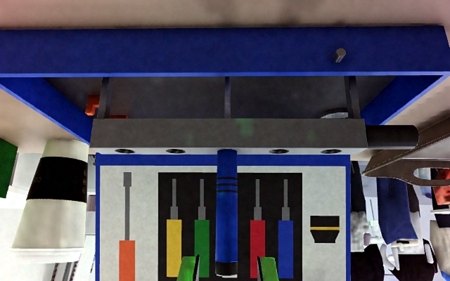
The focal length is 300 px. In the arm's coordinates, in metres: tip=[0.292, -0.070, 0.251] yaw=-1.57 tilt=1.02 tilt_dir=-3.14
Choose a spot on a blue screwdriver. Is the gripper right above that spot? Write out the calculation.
Blue screwdriver: at (229, 269)
Where the gripper would land: (229, 23)
Offset right in the picture ≈ 0.000 m
Offset up in the picture ≈ -0.018 m
Picture right, in the arm's axes = (cos(yaw), sin(yaw)) = (cos(-1.57), sin(-1.57)) = (0.001, -1.000)
Picture up, in the arm's axes = (-sin(yaw), cos(yaw)) = (1.000, 0.001)
Move = offset right · picture right + offset up · picture up = 0.000 · (0.001, -1.000) + (-0.018) · (1.000, 0.001) = (-0.018, 0.000) m
Goal = tip + move = (0.292, -0.070) + (-0.018, 0.000) = (0.274, -0.070) m
Distance to move = √((-0.018)² + 0.000²) = 0.018 m
Lined up (within 0.02 m)? 0.018 < 0.02, so yes
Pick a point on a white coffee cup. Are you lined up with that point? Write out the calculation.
White coffee cup: at (51, 206)
Where the gripper would land: (229, 23)
Offset right in the picture ≈ -0.242 m
Offset up in the picture ≈ -0.239 m
Picture right, in the arm's axes = (cos(yaw), sin(yaw)) = (cos(-1.57), sin(-1.57)) = (0.001, -1.000)
Picture up, in the arm's axes = (-sin(yaw), cos(yaw)) = (1.000, 0.001)
Move = offset right · picture right + offset up · picture up = -0.242 · (0.001, -1.000) + (-0.239) · (1.000, 0.001) = (-0.239, 0.242) m
Goal = tip + move = (0.292, -0.070) + (-0.239, 0.242) = (0.053, 0.172) m
Distance to move = √((-0.239)² + 0.242²) = 0.340 m
Lined up (within 0.02 m)? 0.340 ≥ 0.02, so no
